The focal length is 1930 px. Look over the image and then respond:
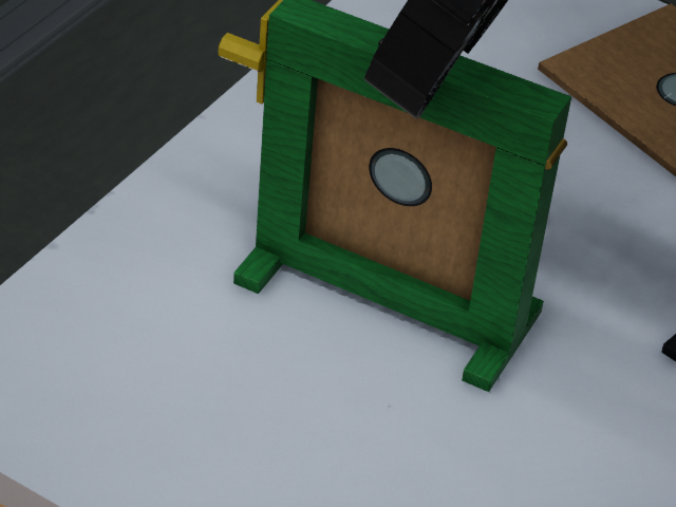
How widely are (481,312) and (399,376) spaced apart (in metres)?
0.05

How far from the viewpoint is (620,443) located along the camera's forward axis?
875 mm

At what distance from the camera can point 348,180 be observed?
2.931 ft

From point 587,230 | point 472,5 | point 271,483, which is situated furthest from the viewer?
point 587,230

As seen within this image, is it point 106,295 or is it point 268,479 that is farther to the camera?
point 106,295

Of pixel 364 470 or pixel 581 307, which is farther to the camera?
pixel 581 307

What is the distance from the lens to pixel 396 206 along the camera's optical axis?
2.916ft

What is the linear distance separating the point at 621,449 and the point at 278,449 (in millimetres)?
155

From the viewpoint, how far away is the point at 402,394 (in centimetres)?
88.7

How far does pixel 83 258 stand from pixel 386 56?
0.23 m

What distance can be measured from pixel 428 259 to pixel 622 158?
6.79 inches

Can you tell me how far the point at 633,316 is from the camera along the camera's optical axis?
93.6cm

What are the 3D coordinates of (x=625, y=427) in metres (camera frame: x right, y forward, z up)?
(0.131, 0.883, -0.079)

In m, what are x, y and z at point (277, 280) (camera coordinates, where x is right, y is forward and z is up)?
(-0.029, 0.936, -0.013)

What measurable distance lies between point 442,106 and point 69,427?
218 mm

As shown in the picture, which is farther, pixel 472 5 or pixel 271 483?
pixel 271 483

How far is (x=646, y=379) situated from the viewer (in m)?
0.91

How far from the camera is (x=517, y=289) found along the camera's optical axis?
2.866 ft

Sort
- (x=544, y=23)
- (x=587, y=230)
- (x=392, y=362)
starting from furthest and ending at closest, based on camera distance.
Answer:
(x=544, y=23)
(x=587, y=230)
(x=392, y=362)

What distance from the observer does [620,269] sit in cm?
96.0

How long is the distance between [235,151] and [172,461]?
0.699 feet

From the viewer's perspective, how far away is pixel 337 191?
0.90m

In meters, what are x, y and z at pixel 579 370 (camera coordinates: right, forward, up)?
(0.113, 0.907, -0.055)
